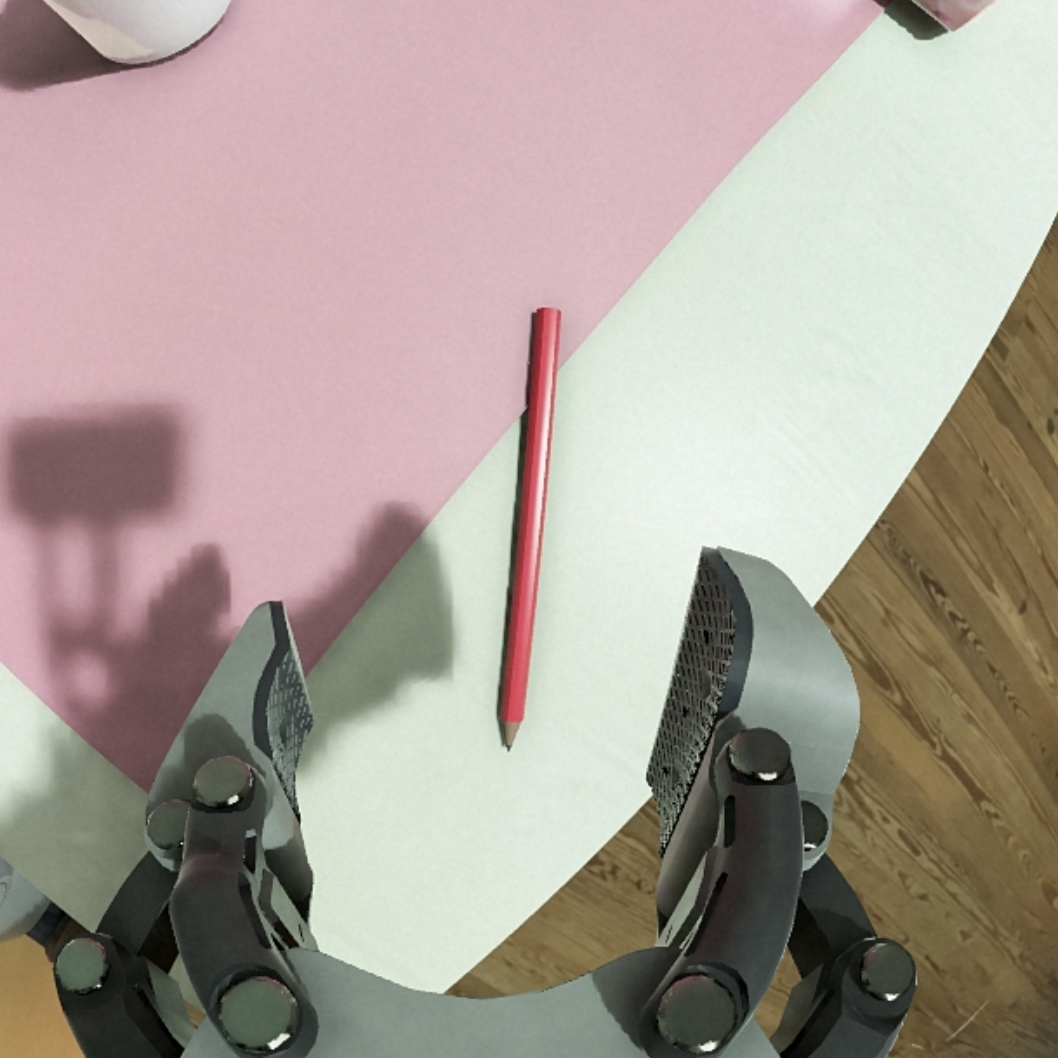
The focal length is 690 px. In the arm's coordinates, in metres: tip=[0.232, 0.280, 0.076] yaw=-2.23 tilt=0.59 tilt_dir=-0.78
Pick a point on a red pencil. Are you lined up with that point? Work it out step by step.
Red pencil: at (541, 423)
Where the gripper would land: (465, 547)
Error right in the image ≈ 0.026 m
Error up in the image ≈ 0.042 m
Image right, in the arm's axes = (cos(yaw), sin(yaw)) = (cos(-2.23), sin(-2.23)) = (-0.612, -0.790)
Image up, in the arm's axes = (-sin(yaw), cos(yaw)) = (0.790, -0.612)
Move = error right * image right + error up * image up = 0.026 * (-0.612, -0.790) + 0.042 * (0.790, -0.612) = (0.017, -0.046) m
New position = tip + move = (0.232, 0.280) + (0.017, -0.046) = (0.249, 0.234) m
Length of the move = sqrt(0.017^2 + (-0.046)^2) = 0.049 m
Lined up (within 0.02 m)? 0.049 >= 0.02, so no
